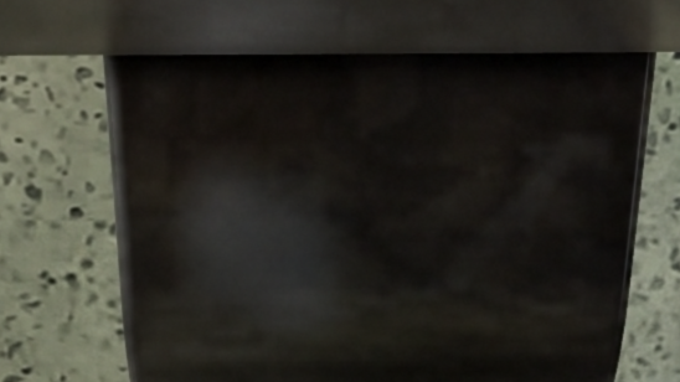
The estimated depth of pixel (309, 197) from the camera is 7.5 cm.
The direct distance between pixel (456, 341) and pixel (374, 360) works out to 0.5 cm.
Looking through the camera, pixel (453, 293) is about 7.8 cm away.
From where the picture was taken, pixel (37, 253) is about 35.0 cm away.
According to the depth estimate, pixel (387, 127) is 7.4 cm from the camera.
